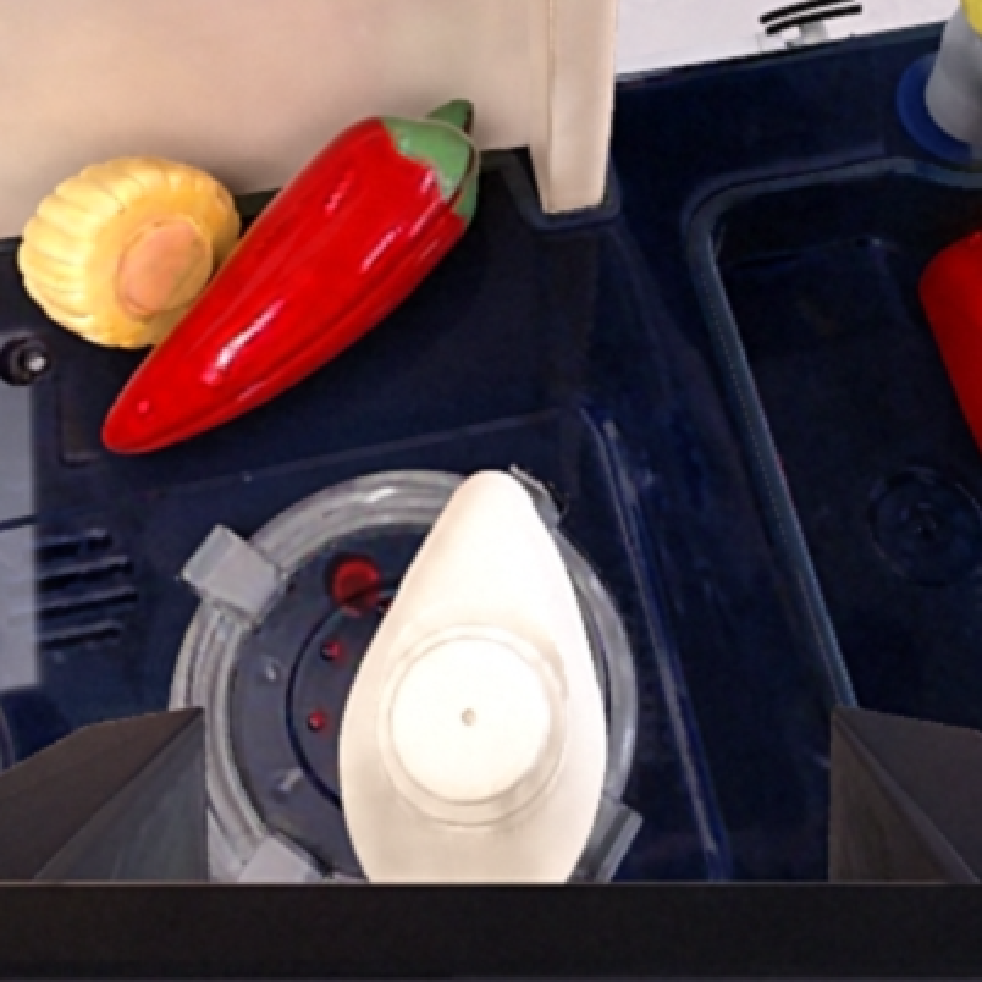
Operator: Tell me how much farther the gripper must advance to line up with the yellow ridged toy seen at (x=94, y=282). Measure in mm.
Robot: 103 mm
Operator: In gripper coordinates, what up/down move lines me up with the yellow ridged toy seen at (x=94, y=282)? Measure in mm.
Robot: 46 mm up
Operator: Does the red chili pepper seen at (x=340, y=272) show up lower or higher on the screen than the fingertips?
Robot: higher
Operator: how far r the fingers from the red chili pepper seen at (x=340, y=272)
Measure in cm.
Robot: 12.3 cm
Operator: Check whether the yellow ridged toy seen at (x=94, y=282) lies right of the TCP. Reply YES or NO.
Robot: NO
